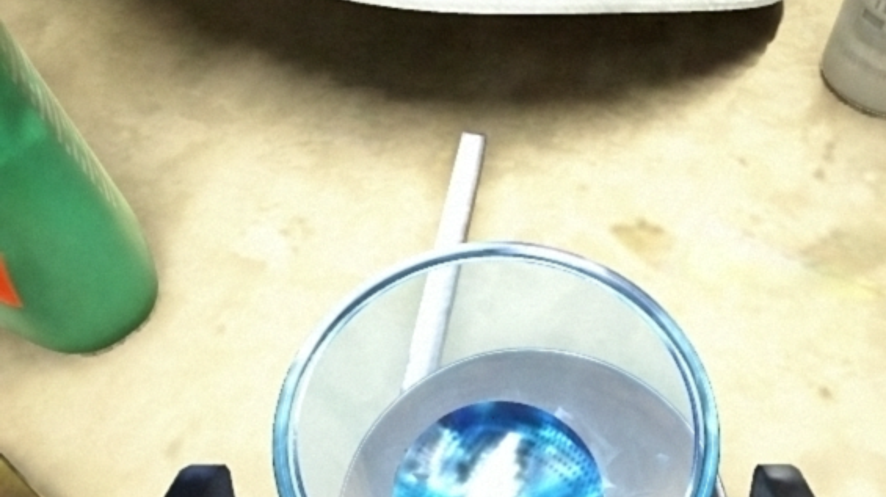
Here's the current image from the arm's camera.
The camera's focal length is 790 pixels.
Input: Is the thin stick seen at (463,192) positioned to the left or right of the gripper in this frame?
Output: Left
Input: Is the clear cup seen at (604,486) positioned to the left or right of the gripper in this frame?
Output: Right
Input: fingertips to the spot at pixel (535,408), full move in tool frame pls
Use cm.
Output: Right: 1.0 cm / down: 1.5 cm / forward: 4.3 cm
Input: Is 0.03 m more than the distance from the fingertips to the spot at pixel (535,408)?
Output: No
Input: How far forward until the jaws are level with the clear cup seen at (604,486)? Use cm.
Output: About 2.5 cm
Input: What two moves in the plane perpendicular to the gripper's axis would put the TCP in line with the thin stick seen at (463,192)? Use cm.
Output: Left: 1.1 cm / up: 1.3 cm
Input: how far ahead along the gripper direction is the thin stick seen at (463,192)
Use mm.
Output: About 134 mm
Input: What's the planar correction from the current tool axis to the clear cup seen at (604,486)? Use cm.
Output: Right: 2.5 cm / down: 2.5 cm
